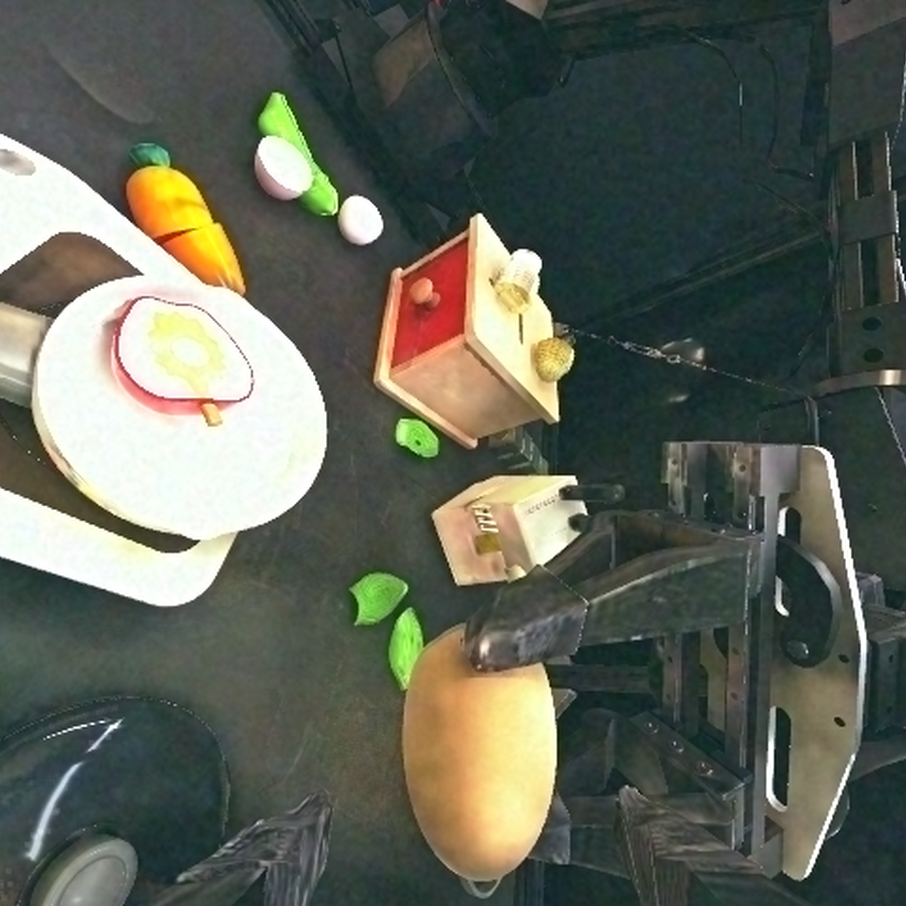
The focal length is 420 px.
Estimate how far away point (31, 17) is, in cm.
22.3
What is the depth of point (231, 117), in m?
0.316
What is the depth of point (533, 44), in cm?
38.4
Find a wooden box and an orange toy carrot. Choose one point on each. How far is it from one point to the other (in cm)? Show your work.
Wooden box: at (452, 297), depth ≈ 36.9 cm
Orange toy carrot: at (165, 199), depth ≈ 22.6 cm
Offset in the image plane ≈ 14.8 cm
Depth offset = 36.9 - 22.6 = 14.3 cm
Total distance = √(offset in the image plane² + depth offset²) = √(14.8² + 14.3²) = 20.6 cm
